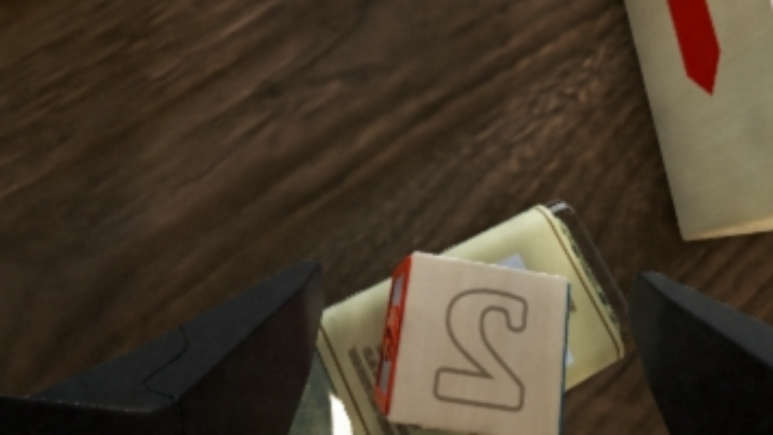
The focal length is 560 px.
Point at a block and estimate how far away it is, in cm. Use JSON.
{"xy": [464, 356], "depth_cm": 9.8}
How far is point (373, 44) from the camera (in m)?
0.19
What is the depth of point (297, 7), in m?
0.19
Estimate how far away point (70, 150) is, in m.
0.17
